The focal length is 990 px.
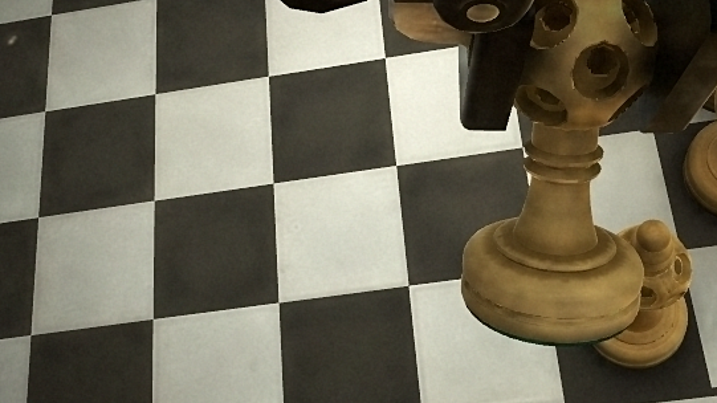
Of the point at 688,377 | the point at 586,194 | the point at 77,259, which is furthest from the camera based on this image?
the point at 77,259

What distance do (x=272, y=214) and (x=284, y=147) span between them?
2.3 cm

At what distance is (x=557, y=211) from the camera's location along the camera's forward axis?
0.163 meters

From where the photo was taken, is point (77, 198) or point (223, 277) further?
point (77, 198)

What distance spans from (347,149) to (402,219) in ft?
0.101

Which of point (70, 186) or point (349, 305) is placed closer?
point (349, 305)

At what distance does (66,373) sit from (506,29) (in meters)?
0.217

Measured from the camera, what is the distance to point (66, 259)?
317 millimetres

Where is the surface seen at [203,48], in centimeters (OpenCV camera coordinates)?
(-5.3, -5.3, 34.1)

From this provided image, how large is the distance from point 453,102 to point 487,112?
0.165 metres

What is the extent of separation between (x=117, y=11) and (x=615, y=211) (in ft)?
0.615

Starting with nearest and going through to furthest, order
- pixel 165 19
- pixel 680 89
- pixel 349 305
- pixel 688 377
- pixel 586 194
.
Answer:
pixel 680 89
pixel 586 194
pixel 688 377
pixel 349 305
pixel 165 19

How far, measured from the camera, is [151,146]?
0.329 m

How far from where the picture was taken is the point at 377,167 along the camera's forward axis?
12.26 inches

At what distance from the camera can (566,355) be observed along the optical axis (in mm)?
278

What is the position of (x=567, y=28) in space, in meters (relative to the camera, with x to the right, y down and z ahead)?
(0.031, -0.026, 0.147)

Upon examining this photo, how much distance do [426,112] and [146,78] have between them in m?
0.098

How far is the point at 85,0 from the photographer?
1.176 feet

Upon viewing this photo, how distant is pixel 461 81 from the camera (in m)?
0.158

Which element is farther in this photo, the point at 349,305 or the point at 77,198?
the point at 77,198

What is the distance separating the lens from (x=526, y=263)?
0.163 m

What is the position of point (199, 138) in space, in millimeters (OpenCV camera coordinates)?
(-52, -21, 327)

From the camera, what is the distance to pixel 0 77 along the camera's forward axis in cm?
35.1
